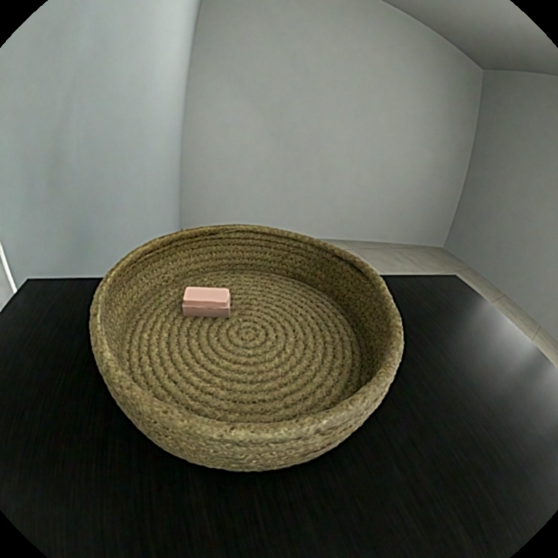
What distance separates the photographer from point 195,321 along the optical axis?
0.614 feet

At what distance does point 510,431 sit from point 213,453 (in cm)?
22.3

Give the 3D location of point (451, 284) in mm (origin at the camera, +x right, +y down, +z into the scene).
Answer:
(266, 8, 321)

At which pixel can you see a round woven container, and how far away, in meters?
[289, 366], 0.163 meters

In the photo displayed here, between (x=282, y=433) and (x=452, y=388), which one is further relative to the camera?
(x=452, y=388)

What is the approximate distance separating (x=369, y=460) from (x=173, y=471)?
0.354ft

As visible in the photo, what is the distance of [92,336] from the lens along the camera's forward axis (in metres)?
0.099

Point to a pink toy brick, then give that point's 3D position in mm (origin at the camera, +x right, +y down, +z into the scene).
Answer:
(199, 306), at (-62, 22, 187)

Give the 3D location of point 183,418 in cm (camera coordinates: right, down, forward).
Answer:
(-3.5, 5.1, 7.7)

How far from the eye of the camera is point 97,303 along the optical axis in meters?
0.118

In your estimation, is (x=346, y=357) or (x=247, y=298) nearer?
(x=346, y=357)

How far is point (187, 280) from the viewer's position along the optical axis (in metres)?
0.235

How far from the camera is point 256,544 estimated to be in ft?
0.220

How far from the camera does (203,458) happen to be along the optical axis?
0.275 ft

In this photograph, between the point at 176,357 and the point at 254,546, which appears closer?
the point at 254,546

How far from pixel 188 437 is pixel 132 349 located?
10.3cm

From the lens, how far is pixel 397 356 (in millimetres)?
118

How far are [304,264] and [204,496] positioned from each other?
21.4cm

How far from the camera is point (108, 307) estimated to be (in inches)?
5.38
